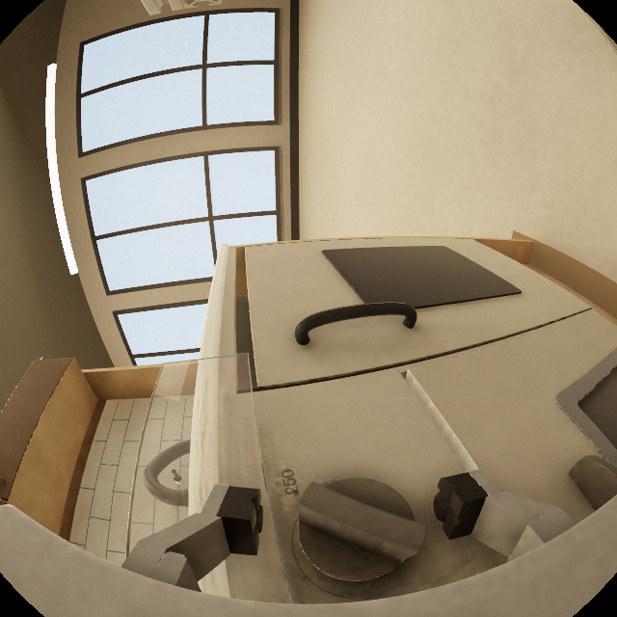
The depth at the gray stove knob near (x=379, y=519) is 0.065 metres.
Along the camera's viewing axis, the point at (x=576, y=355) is 0.152 metres out.
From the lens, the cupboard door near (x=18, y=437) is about 0.213 metres away.
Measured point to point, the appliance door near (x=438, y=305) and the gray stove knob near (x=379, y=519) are 0.197 metres apart.
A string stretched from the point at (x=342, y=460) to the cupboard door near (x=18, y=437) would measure 0.459 metres.
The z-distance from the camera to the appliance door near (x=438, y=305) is 0.227 metres.
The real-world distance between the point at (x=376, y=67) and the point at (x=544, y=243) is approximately 1.152 metres.
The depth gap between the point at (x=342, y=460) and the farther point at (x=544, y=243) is 0.365 metres.
